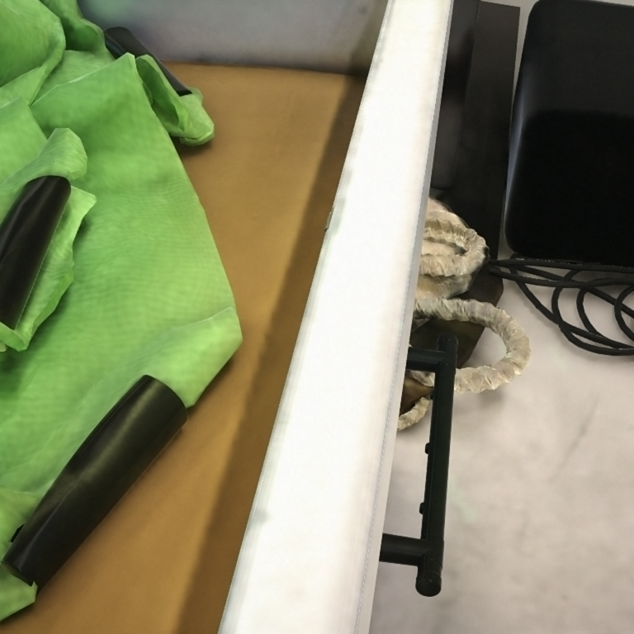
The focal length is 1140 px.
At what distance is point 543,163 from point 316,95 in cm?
77.1

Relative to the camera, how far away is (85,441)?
0.209 m

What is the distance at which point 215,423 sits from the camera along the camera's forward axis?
0.755 ft

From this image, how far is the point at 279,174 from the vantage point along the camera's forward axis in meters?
0.310

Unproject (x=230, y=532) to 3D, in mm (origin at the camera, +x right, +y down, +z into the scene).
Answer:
(-16, 39, 208)

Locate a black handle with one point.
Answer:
(431, 585)

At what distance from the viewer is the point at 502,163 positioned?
1323mm

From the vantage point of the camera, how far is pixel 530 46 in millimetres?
1236

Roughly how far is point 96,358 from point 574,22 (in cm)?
111.8

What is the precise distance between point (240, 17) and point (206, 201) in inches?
3.43

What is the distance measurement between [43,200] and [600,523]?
0.716 metres

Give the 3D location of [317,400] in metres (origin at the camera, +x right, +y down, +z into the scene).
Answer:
(0.000, 0.010, 0.134)

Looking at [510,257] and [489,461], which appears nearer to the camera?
[489,461]

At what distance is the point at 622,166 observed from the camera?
42.55 inches

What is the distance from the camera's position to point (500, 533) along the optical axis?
86.9cm

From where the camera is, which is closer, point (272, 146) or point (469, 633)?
point (272, 146)

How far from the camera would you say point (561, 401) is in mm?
996

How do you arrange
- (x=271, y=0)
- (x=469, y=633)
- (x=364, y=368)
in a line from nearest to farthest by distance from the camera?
(x=364, y=368) → (x=271, y=0) → (x=469, y=633)
